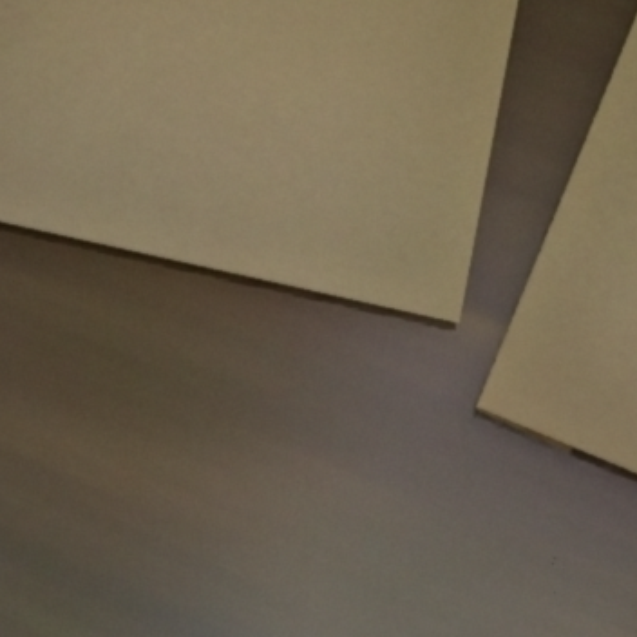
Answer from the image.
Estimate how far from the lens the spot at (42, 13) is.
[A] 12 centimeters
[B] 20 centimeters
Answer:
B
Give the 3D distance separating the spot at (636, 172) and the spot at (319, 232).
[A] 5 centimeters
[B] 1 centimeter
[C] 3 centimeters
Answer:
A
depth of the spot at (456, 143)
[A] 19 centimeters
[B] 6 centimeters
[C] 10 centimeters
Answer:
A
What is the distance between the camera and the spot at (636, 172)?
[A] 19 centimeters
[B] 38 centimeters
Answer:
A
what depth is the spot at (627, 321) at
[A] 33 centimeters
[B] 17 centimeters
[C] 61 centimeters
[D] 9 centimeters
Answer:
B
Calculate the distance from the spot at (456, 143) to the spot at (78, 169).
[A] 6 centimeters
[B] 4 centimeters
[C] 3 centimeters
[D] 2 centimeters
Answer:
A
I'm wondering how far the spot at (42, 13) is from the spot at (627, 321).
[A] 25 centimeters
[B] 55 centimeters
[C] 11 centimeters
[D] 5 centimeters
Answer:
C
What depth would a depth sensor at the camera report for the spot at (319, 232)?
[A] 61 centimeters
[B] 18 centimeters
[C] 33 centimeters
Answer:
B
